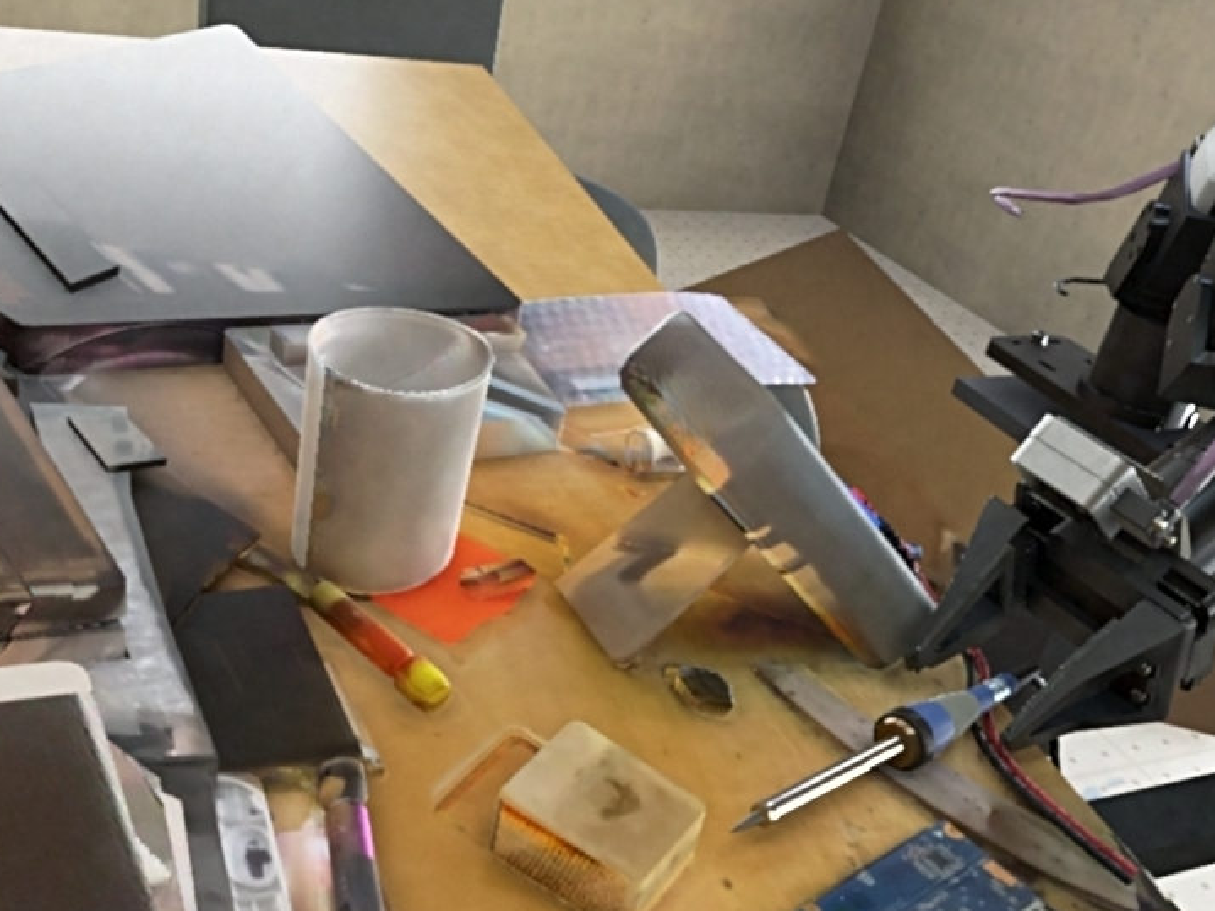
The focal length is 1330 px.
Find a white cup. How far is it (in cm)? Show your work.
Pixel: (379, 494)
Edge pixels: (381, 593), (404, 309)
Size in the image = √((404 − 381)² + (593 − 309)²) = 285 px
True size ≈ 12.5 cm
Distance = focal length × true size / size in the image = 1330 × 12.5 / 285 = 58.3 cm
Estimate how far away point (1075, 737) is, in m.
1.932
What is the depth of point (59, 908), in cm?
31.7
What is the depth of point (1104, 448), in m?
0.510
